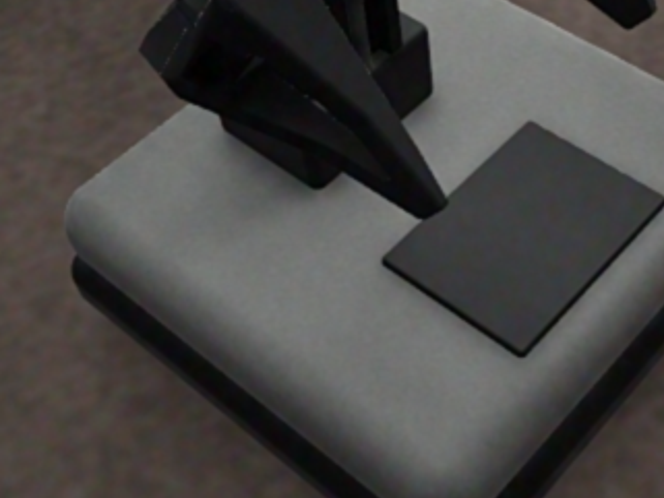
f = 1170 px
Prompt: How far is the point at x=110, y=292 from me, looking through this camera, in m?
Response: 1.101

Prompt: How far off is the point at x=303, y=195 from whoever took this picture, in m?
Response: 1.022

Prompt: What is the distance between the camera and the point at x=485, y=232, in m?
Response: 0.963

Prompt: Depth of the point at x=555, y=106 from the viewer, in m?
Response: 1.047

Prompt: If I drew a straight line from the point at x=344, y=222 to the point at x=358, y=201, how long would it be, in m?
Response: 0.025

